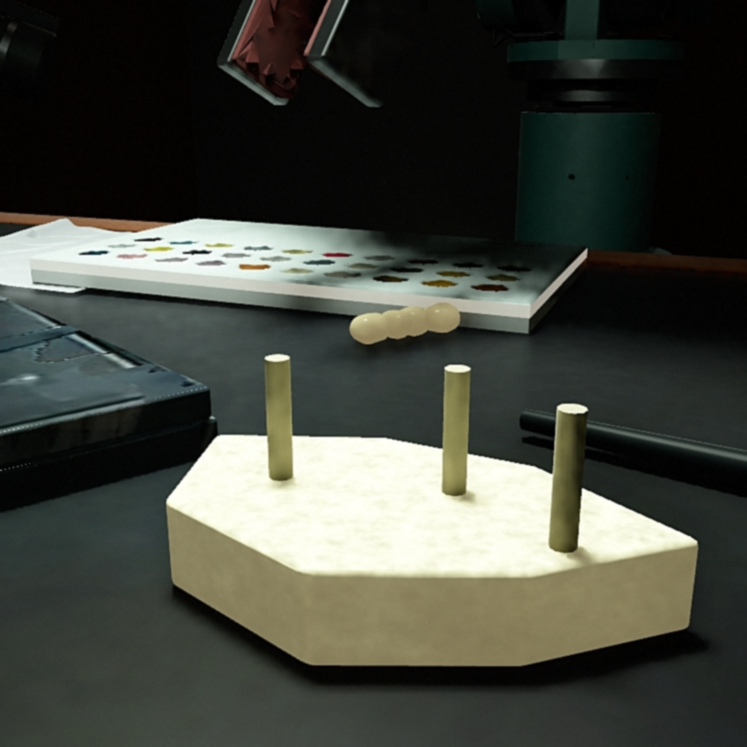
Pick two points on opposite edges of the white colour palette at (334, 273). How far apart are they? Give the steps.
Actual size ≈ 15.4 cm
Edges: (43, 253), (565, 290)
Size in the image = √((565 − 43)² + (290 − 253)²) = 523 px
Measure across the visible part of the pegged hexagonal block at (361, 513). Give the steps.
Actual size ≈ 5.7 cm
Edges: (166, 502), (680, 532)
Size in the image = √((680 − 166)² + (532 − 502)²) = 515 px
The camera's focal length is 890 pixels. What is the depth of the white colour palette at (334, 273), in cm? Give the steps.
Depth = focal length × actual size ÷ size in the image = 890 × 15.4 ÷ 523 = 26.2 cm
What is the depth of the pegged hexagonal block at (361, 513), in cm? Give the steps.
Depth = focal length × actual size ÷ size in the image = 890 × 5.7 ÷ 515 = 9.9 cm
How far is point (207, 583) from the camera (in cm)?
10.0
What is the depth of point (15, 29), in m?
0.708
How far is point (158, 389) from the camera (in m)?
0.141
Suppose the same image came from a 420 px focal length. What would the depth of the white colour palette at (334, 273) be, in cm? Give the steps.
Depth = focal length × actual size ÷ size in the image = 420 × 15.4 ÷ 523 = 12.4 cm
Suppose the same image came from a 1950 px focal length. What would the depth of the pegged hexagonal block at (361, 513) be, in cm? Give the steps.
Depth = focal length × actual size ÷ size in the image = 1950 × 5.7 ÷ 515 = 21.6 cm
